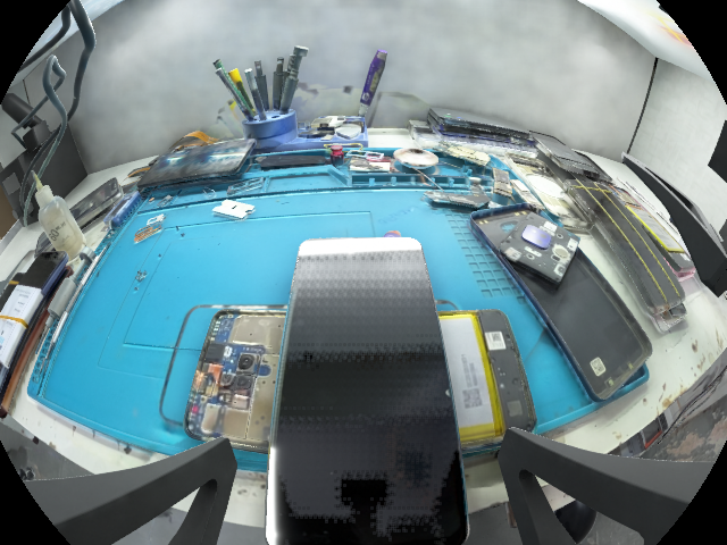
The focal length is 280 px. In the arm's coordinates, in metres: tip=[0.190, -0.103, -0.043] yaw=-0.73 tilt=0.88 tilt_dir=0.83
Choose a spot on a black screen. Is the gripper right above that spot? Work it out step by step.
Black screen: pixel (374, 366)
Where the gripper would land: (366, 464)
Offset right in the picture ≈ 0.004 m
Offset up in the picture ≈ 0.042 m
Picture right, in the arm's axes = (cos(yaw), sin(yaw)) = (cos(-0.73), sin(-0.73)) = (0.745, -0.667)
Picture up, in the arm's axes = (-sin(yaw), cos(yaw)) = (0.667, 0.745)
Move = offset right * picture right + offset up * picture up = 0.004 * (0.745, -0.667) + 0.042 * (0.667, 0.745) = (0.031, 0.029) m
Target = tip + move = (0.190, -0.103) + (0.031, 0.029) = (0.221, -0.074) m
Distance to move = sqrt(0.031^2 + 0.029^2) = 0.042 m
Lined up (within 0.02 m)? 0.042 >= 0.02, so no
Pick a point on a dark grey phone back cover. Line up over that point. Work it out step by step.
Dark grey phone back cover: pixel (612, 332)
Where the gripper would land: (366, 464)
Offset right in the picture ≈ 0.172 m
Offset up in the picture ≈ 0.054 m
Picture right, in the arm's axes = (cos(yaw), sin(yaw)) = (cos(-0.73), sin(-0.73)) = (0.745, -0.667)
Picture up, in the arm's axes = (-sin(yaw), cos(yaw)) = (0.667, 0.745)
Move = offset right * picture right + offset up * picture up = 0.172 * (0.745, -0.667) + 0.054 * (0.667, 0.745) = (0.164, -0.074) m
Target = tip + move = (0.190, -0.103) + (0.164, -0.074) = (0.354, -0.177) m
Distance to move = sqrt(0.164^2 + (-0.074)^2) = 0.180 m
Lined up already (within 0.02 m)? 0.180 >= 0.02, so no
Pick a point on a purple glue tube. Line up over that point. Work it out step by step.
Purple glue tube: pixel (366, 101)
Where the gripper would land: (366, 464)
Offset right in the picture ≈ 0.003 m
Offset up in the picture ≈ 0.369 m
Picture right, in the arm's axes = (cos(yaw), sin(yaw)) = (cos(-0.73), sin(-0.73)) = (0.745, -0.667)
Picture up, in the arm's axes = (-sin(yaw), cos(yaw)) = (0.667, 0.745)
Move = offset right * picture right + offset up * picture up = 0.003 * (0.745, -0.667) + 0.369 * (0.667, 0.745) = (0.248, 0.273) m
Target = tip + move = (0.190, -0.103) + (0.248, 0.273) = (0.438, 0.170) m
Distance to move = sqrt(0.248^2 + 0.273^2) = 0.369 m
Lined up already (within 0.02 m)? 0.369 >= 0.02, so no
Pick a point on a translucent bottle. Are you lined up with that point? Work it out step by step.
Translucent bottle: pixel (58, 217)
Where the gripper would land: (366, 464)
Offset right in the picture ≈ -0.310 m
Offset up in the picture ≈ 0.138 m
Picture right, in the arm's axes = (cos(yaw), sin(yaw)) = (cos(-0.73), sin(-0.73)) = (0.745, -0.667)
Picture up, in the arm's axes = (-sin(yaw), cos(yaw)) = (0.667, 0.745)
Move = offset right * picture right + offset up * picture up = -0.310 * (0.745, -0.667) + 0.138 * (0.667, 0.745) = (-0.139, 0.310) m
Target = tip + move = (0.190, -0.103) + (-0.139, 0.310) = (0.051, 0.207) m
Distance to move = sqrt((-0.139)^2 + 0.310^2) = 0.340 m
Lined up (within 0.02 m)? 0.340 >= 0.02, so no
